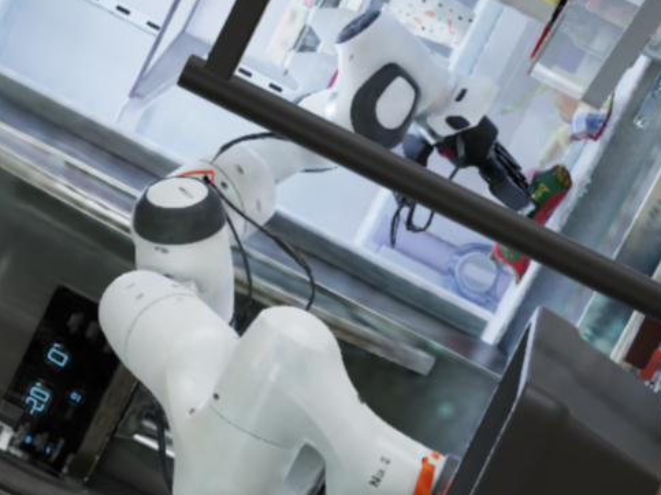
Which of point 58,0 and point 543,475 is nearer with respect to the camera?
point 543,475

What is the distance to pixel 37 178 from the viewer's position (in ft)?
12.26

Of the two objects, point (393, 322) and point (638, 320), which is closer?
point (638, 320)

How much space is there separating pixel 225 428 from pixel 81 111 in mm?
812

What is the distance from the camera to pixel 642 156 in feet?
12.52

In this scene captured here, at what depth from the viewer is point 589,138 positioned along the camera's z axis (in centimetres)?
390.0

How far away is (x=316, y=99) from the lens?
3.80 metres

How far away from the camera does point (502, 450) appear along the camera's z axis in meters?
2.75

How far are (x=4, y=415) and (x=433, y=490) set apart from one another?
0.88 m

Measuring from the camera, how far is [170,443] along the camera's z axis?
3.89 m

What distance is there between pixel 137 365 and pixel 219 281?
0.603ft

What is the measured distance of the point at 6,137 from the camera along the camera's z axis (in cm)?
378.0

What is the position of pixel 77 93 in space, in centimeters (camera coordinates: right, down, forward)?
(-37.2, -22.6, 453.5)

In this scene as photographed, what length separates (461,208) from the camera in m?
2.90

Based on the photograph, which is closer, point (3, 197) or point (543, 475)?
point (543, 475)

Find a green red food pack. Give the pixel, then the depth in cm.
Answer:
(546, 189), 389.1 cm

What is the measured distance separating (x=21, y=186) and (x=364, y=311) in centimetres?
44.9

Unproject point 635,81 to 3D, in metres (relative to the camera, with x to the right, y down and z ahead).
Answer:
(0.373, -0.203, 3.792)
